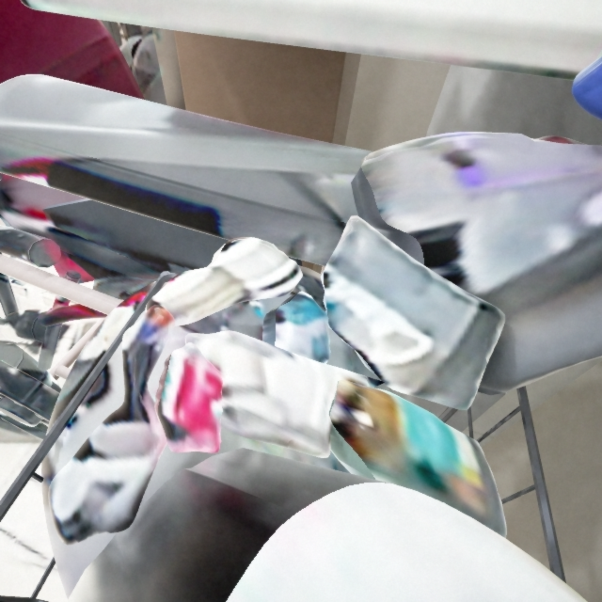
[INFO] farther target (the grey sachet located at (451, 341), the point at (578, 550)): The point at (578, 550).
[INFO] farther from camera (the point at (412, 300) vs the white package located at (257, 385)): The point at (412, 300).
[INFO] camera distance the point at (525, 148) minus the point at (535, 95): -32 centimeters.
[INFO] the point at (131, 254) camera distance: 45 centimeters.
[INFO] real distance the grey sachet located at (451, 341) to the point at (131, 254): 41 centimeters.
